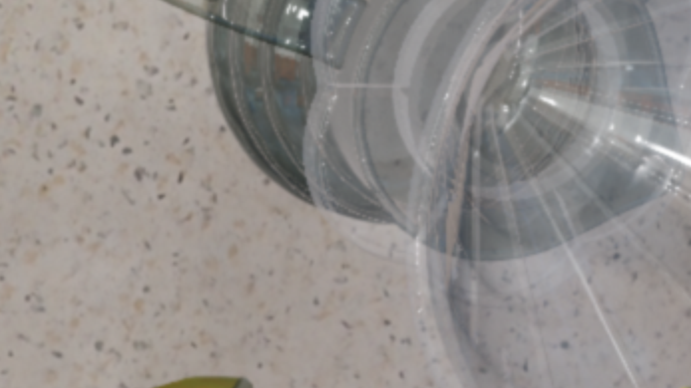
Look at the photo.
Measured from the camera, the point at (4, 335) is 0.30 m away.
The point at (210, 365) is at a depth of 0.33 m.
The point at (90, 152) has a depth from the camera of 0.29 m.
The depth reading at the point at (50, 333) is 0.31 m.
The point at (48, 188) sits 0.29 m from the camera.
